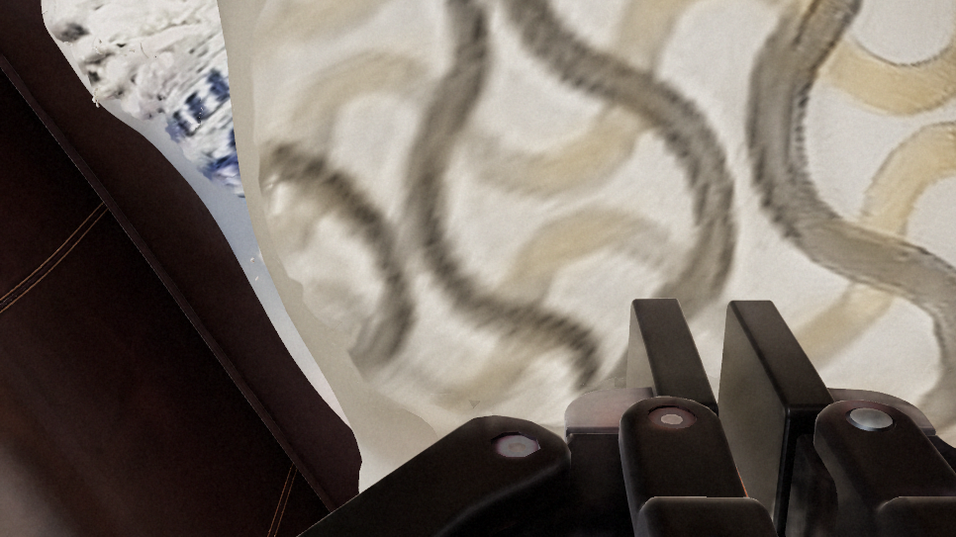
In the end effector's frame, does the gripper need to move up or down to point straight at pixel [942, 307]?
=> down
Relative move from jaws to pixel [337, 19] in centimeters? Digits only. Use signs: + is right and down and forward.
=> (-10.4, -0.2, 34.5)
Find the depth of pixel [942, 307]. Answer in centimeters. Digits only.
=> 44.4
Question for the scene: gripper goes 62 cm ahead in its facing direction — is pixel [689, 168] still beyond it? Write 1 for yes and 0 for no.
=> 0
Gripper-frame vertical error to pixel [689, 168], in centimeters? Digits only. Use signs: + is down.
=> 5.0
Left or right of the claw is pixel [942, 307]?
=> right
